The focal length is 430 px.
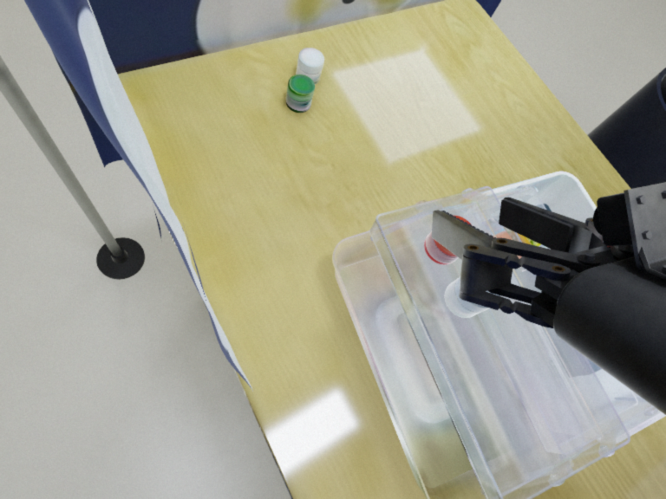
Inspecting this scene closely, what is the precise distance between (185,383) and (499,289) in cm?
100.2

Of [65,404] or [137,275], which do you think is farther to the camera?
[137,275]

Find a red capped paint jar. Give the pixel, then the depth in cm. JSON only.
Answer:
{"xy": [440, 257], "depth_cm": 36.5}

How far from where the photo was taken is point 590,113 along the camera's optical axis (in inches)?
70.83

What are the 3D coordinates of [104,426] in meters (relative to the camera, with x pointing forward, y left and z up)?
(1.001, 0.537, -0.417)

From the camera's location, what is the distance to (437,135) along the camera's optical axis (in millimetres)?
580

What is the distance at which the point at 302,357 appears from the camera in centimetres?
42.6

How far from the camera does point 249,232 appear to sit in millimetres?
467

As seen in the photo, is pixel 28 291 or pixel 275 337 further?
pixel 28 291

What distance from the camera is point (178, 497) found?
3.202 ft

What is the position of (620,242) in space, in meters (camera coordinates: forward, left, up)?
(0.198, -0.134, 0.003)

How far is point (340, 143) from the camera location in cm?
54.1

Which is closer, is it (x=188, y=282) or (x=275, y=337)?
(x=275, y=337)

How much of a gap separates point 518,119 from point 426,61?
16.1 centimetres

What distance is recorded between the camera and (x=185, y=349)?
43.48 inches

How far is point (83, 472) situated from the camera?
3.145 feet

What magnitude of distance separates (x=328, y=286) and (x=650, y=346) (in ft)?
1.07

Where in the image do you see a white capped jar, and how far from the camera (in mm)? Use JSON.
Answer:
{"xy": [455, 304], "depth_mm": 348}

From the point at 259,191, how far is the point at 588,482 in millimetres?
463
